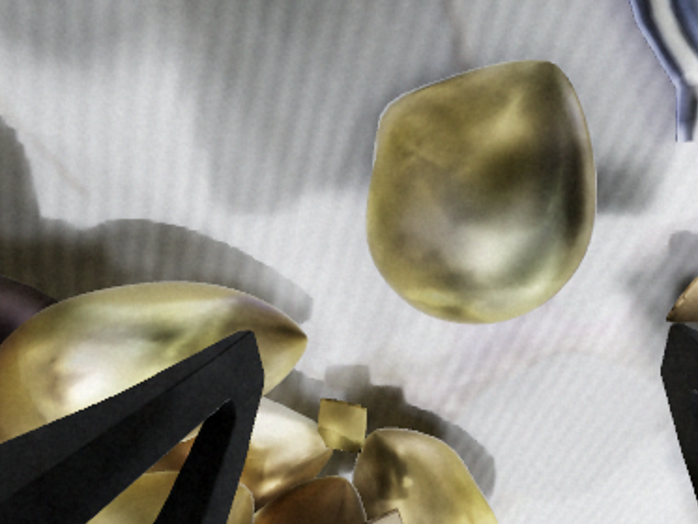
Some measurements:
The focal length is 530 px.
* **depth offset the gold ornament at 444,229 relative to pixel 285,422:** -6 cm
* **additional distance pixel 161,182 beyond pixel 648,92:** 5 cm
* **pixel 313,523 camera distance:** 18 cm
